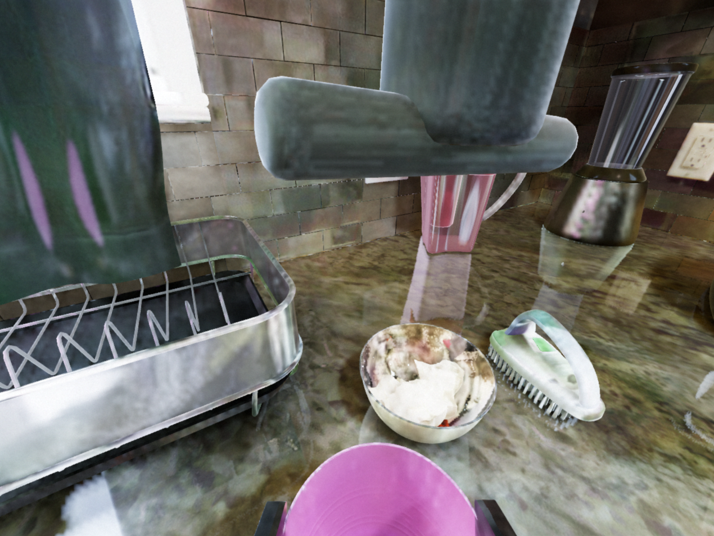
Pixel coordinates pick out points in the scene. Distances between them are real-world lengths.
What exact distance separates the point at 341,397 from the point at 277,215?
36.2 centimetres

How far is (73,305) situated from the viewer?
0.40 meters

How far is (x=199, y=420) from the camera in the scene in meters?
0.24

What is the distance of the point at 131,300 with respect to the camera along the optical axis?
398 mm

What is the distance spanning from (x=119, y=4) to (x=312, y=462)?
0.47 meters

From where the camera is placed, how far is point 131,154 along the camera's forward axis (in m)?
0.32

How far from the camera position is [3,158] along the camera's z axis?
11.64 inches

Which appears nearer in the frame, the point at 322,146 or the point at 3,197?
the point at 322,146

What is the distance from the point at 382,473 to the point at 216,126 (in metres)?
0.49

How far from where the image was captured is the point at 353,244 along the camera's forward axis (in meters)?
0.67

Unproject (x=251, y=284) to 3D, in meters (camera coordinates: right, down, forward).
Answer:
(-0.168, 0.027, 0.450)

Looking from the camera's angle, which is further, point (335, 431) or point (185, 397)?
point (335, 431)

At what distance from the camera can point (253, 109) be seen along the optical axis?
0.45 metres

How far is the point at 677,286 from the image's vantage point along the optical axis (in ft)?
1.67

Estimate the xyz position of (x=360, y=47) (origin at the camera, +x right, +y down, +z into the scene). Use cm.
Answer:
(0.6, -38.3, 49.7)

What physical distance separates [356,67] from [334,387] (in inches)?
20.63

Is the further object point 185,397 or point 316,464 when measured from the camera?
point 316,464
